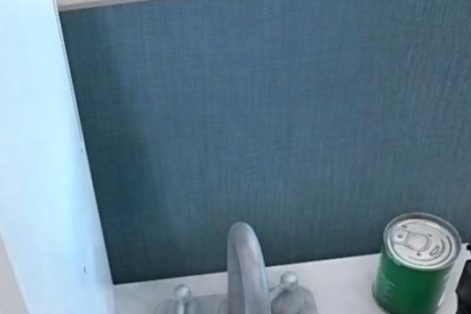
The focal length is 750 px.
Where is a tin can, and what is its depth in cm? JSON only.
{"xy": [402, 273], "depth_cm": 67.4}
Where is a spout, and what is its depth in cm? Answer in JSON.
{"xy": [251, 272], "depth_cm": 57.0}
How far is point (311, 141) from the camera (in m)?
0.678
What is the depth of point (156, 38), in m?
0.590
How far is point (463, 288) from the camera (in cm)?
57.9
